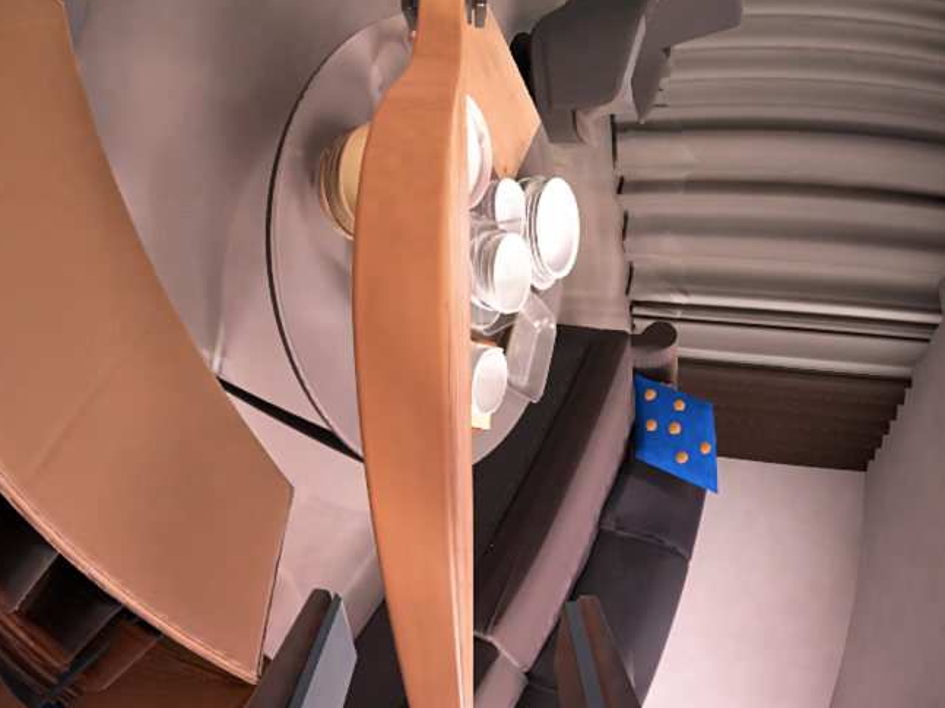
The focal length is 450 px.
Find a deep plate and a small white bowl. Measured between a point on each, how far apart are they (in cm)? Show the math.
Deep plate: at (549, 210), depth ≈ 86.4 cm
Small white bowl: at (513, 297), depth ≈ 65.5 cm
Difference in the image plane ≈ 20.4 cm
Depth difference = 86.4 - 65.5 = 20.9 cm
Straight-line distance = √(difference in the image plane² + depth difference²) = √(20.4² + 20.9²) = 29.2 cm
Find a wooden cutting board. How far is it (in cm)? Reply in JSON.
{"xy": [427, 226], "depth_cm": 6.6}
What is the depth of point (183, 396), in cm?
21.0
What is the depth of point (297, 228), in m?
0.452
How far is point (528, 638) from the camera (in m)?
1.211
